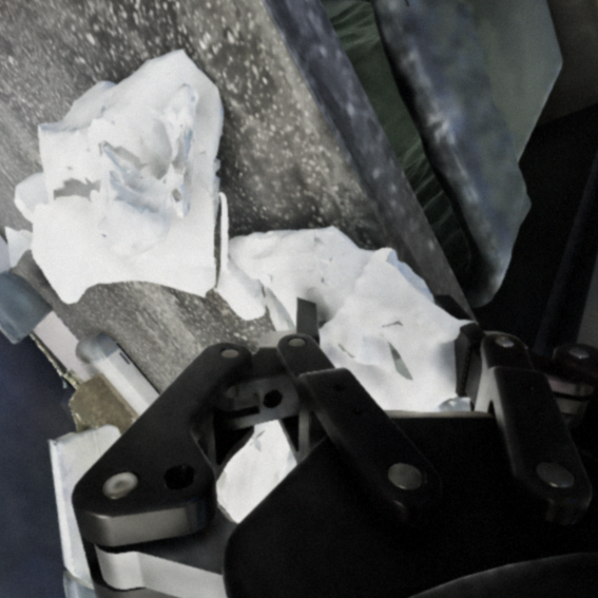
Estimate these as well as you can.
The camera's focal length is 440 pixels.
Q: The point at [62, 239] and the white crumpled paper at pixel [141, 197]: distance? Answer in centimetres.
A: roughly 7.9 cm
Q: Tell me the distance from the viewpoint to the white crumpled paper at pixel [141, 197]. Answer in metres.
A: roughly 0.165 m
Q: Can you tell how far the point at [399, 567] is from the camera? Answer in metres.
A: roughly 0.065 m
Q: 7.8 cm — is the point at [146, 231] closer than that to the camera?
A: no
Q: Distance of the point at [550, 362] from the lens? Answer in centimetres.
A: roughly 12.6 cm
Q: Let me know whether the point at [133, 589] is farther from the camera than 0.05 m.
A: yes
